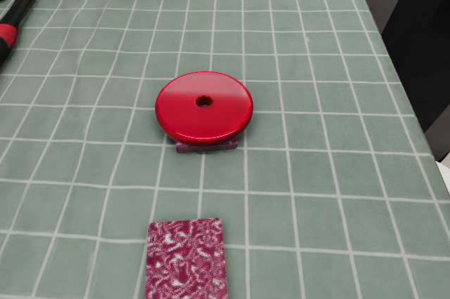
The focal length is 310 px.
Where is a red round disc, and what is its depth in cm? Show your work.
Pixel: (180, 97)
Endpoints: (155, 108), (253, 108)
Span in pixels = 253 − 155 = 98 px
Real span ≈ 9.4 cm
Depth = focal length × real span / span in pixels = 310 × 9.4 / 98 = 29.7 cm
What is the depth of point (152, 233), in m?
0.245
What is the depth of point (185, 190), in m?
0.274
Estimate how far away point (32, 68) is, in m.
0.380
